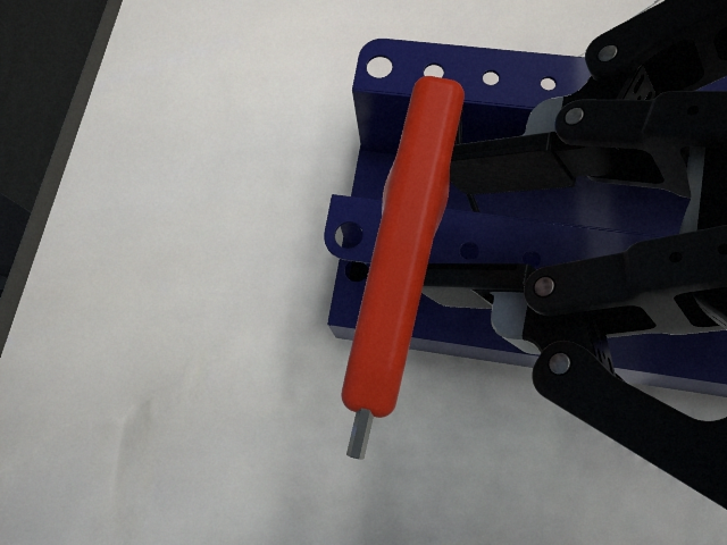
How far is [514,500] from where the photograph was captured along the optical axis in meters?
0.270

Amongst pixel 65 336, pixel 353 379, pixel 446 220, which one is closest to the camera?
pixel 353 379

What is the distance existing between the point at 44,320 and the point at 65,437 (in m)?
0.059

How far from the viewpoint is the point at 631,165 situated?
17.4cm

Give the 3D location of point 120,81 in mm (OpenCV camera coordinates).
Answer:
(-134, -106, 346)

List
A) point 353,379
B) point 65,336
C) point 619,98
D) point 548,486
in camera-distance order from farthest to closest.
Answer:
point 65,336
point 548,486
point 619,98
point 353,379

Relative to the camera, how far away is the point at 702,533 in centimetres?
26.1

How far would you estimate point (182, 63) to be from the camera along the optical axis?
346 mm

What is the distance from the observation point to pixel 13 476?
288 mm

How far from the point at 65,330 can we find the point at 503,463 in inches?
8.55

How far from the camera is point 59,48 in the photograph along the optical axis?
1.370m

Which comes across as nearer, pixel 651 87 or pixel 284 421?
pixel 651 87

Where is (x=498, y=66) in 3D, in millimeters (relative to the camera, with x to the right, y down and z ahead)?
(51, -79, 239)

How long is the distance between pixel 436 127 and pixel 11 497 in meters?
0.262

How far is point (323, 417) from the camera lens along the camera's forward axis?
0.286 m

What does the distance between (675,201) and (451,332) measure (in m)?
0.113

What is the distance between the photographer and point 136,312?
30.7 cm

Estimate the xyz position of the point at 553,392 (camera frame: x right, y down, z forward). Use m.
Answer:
(0.043, 0.027, 0.141)

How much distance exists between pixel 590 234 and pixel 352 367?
11.6cm

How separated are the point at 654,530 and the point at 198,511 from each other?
7.73 inches

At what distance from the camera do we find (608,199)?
0.273 meters

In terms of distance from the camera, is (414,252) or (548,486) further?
(548,486)

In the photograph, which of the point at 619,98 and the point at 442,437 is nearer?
the point at 619,98
